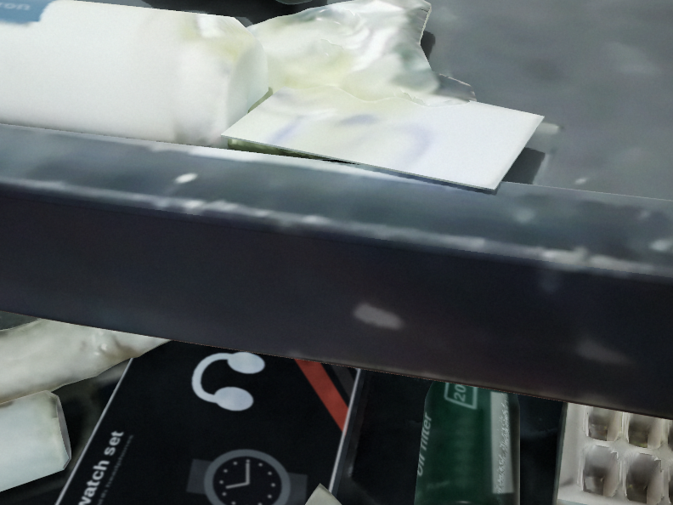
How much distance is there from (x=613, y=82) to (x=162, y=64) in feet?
0.486

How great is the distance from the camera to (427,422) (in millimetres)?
643

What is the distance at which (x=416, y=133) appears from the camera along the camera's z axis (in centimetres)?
22.1

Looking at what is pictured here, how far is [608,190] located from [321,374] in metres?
0.533

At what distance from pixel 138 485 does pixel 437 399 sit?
0.245 meters

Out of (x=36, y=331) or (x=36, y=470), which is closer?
(x=36, y=470)

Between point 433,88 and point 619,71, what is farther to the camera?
point 619,71

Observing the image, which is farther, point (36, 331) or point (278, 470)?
point (36, 331)

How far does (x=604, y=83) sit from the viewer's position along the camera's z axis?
0.269 m

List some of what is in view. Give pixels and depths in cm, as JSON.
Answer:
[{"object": "white paper slip", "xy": [359, 137], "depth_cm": 21.8}, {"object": "translucent bag", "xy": [380, 59], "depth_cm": 25.6}]

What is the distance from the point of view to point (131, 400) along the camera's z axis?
720 millimetres

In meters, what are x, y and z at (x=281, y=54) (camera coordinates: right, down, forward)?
(-0.017, -0.063, 0.260)

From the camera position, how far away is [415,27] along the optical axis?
0.898 feet

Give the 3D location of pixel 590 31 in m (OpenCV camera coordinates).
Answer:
(0.094, -0.082, 0.299)

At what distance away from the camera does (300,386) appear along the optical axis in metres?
0.724

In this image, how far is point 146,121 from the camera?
0.220 meters

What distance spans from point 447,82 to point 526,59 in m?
0.048

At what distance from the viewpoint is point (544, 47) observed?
0.291m
